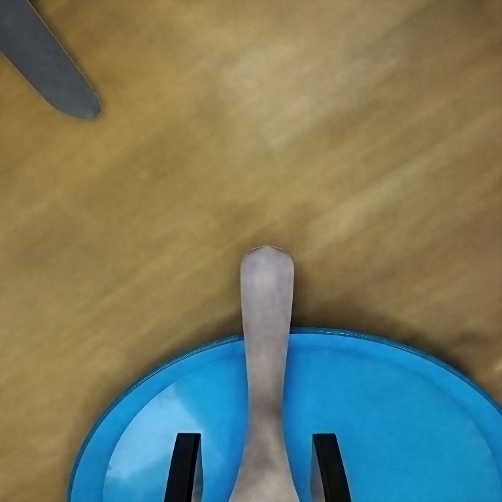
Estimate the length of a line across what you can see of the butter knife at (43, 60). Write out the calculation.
True span ≈ 1.5 cm
Opposite edges: (23, 76), (62, 47)
Apparent span = √((62 − 23)² + (76 − 47)²) = 49 px
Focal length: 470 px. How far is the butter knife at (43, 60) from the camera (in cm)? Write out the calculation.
Depth = focal length × true span / apparent span = 470 × 1.5 / 49 = 14.4 cm
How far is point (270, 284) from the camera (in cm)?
13.9
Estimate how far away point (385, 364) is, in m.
0.162
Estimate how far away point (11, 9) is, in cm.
13.4
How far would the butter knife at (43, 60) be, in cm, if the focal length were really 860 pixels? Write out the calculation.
Depth = focal length × true span / apparent span = 860 × 1.5 / 49 = 26.3 cm
